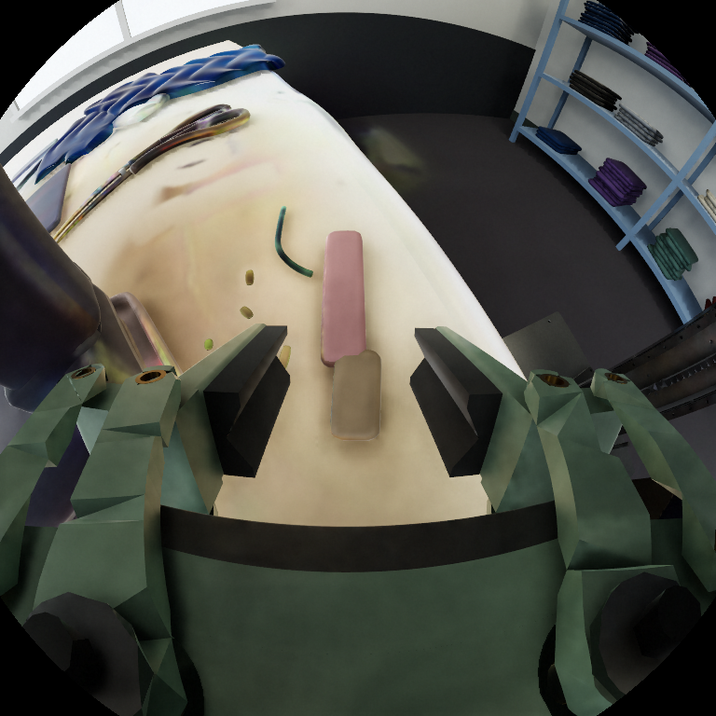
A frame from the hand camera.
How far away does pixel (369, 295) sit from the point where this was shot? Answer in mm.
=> About 135 millimetres.
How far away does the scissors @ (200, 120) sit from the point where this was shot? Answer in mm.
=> About 199 millimetres.
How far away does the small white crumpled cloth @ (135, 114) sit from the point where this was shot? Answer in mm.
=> About 218 millimetres.
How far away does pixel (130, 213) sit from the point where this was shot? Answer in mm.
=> About 159 millimetres.
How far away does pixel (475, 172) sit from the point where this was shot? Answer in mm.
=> About 1499 millimetres.
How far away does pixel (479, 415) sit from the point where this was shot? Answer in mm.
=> About 55 millimetres.
